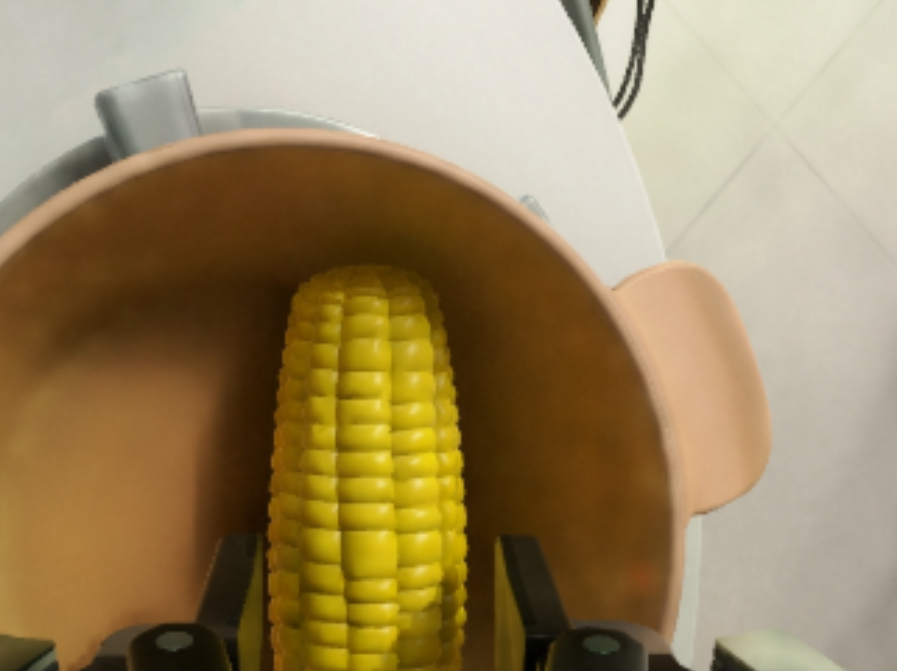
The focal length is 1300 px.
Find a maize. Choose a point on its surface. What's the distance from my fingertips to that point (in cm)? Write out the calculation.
Where the fingertips would meet: pixel (380, 593), depth ≈ 20.6 cm
Maize: pixel (384, 406), depth ≈ 20.1 cm
Ahead = object depth - fingertip depth = 20.1 - 20.6 = -0.5 cm
Right of the fingertips ≈ 0.0 cm
Down from the fingertips ≈ -3.0 cm
Straight-line distance = sqrt(ahead^2 + right^2 + down^2) = sqrt((-0.5)^2 + 0.0^2 + (-3.0)^2) = 3.0 cm
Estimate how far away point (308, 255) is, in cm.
22.2
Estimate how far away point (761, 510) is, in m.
1.32
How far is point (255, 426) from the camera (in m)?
0.23
